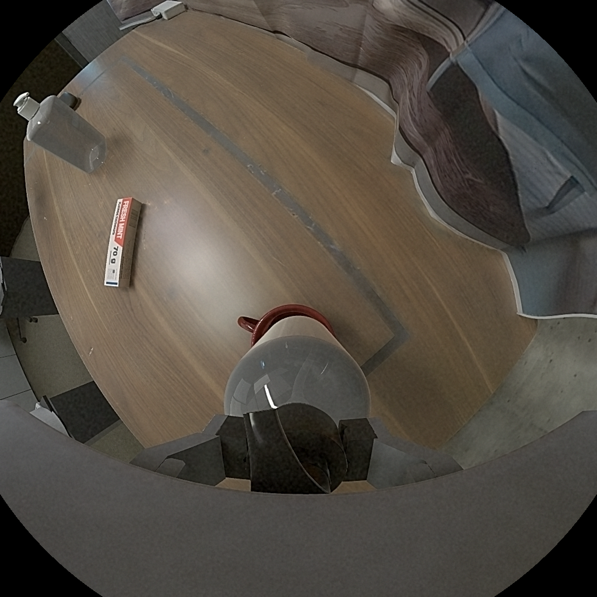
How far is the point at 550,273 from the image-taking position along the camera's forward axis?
22.1 cm

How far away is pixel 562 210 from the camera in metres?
0.143

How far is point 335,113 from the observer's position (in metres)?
0.330

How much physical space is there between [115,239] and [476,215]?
52.4 cm

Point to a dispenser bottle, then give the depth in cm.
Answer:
[91,143], 27.3 cm

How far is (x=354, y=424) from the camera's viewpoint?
0.074 meters

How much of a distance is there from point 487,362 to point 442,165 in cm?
32.8

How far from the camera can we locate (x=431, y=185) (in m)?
0.283

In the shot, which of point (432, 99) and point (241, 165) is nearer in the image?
point (432, 99)

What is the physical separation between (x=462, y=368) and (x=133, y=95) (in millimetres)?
869

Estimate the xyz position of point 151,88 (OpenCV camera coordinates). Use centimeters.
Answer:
(-32.8, -46.8, 33.3)

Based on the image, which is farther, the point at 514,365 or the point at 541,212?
the point at 514,365

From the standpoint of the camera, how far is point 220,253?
1.094 feet

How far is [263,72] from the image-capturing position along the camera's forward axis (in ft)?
1.085

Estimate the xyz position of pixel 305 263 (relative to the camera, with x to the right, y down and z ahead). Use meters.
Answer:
(0.009, -0.048, 0.332)

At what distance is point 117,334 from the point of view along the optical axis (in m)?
0.336

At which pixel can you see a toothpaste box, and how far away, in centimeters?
(122, 214), 30.5 centimeters

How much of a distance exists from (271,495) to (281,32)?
0.663 m

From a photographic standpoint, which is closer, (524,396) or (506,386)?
(524,396)
